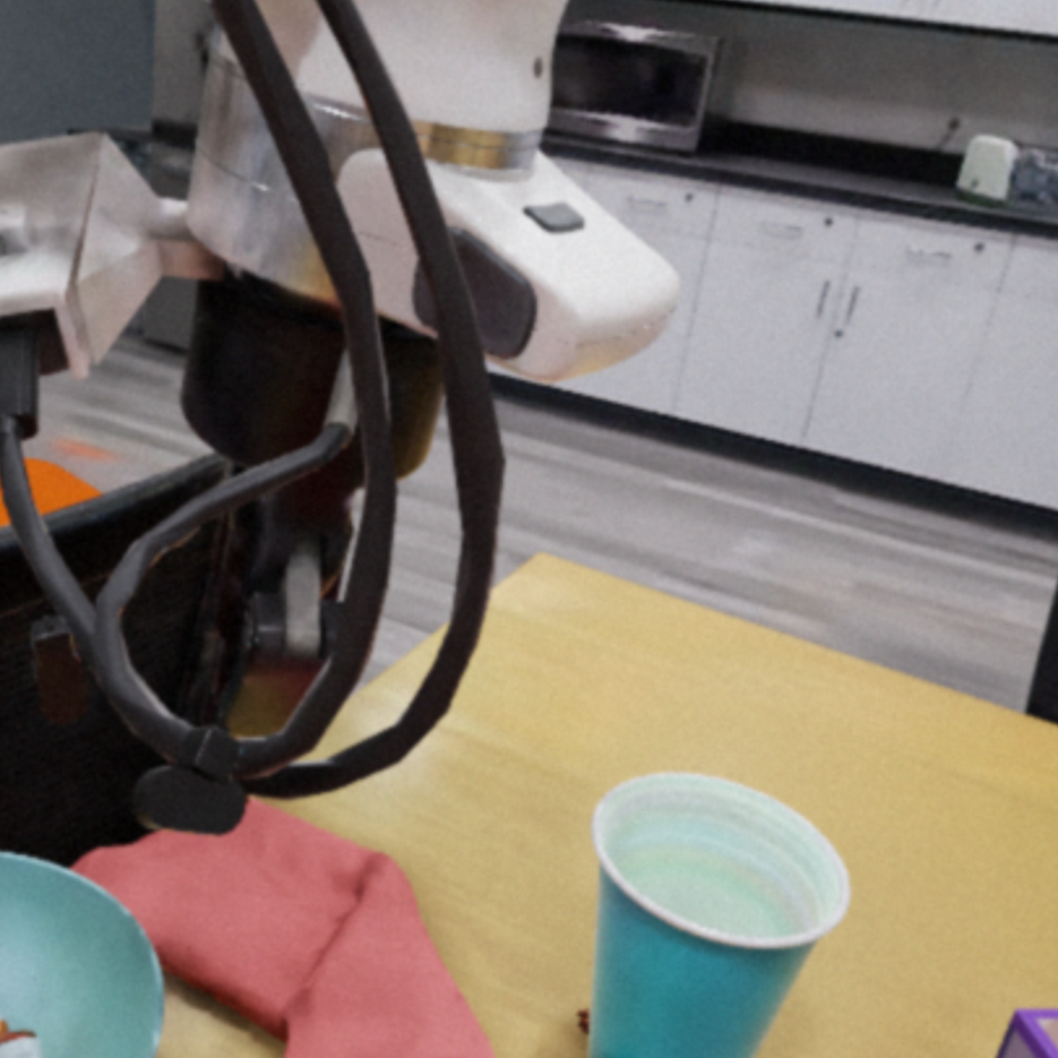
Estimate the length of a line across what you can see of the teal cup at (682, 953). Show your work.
True size ≈ 8.1 cm
Endpoints: (594, 952), (809, 955)
Size in pixels = sqrt((809 - 594)^2 + (955 - 952)^2) = 215 px
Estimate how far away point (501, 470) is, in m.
0.141
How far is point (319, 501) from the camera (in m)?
0.318
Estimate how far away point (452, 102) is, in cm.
26.6
